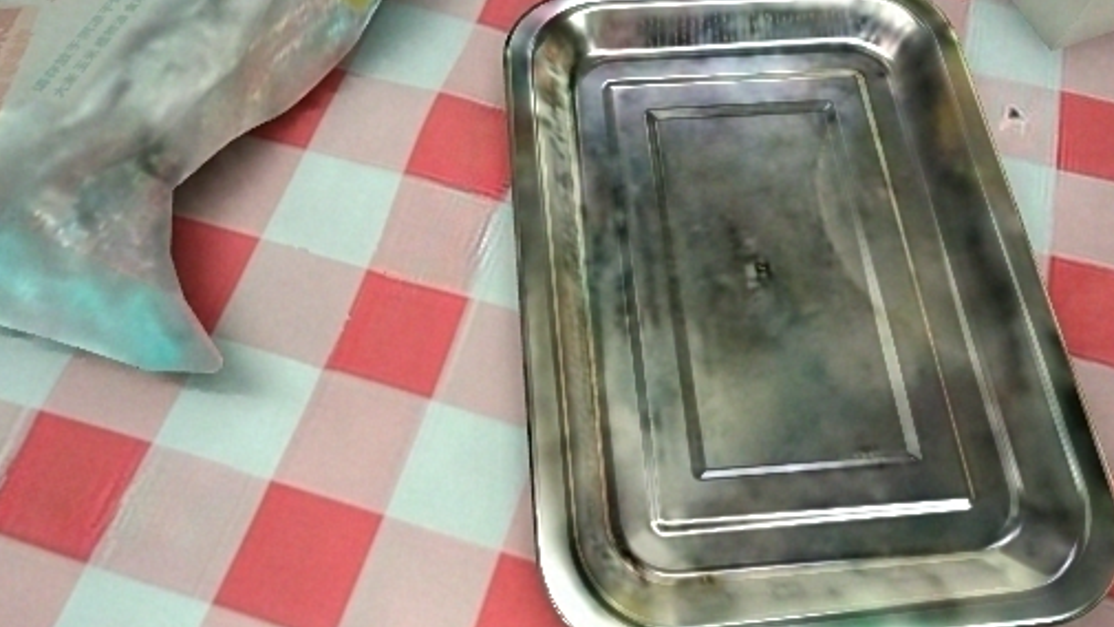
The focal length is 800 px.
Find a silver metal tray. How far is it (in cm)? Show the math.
Pixel: (828, 455)
Edges: (521, 341), (1045, 282)
Apparent size = √((1045 − 521)² + (341 − 282)²) = 527 px
Actual size ≈ 18.3 cm
Distance from the camera = focal length × actual size ÷ apparent size = 800 × 18.3 ÷ 527 = 27.8 cm
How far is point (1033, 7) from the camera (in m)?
0.339
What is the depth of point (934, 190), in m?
0.306
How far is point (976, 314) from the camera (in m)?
0.284
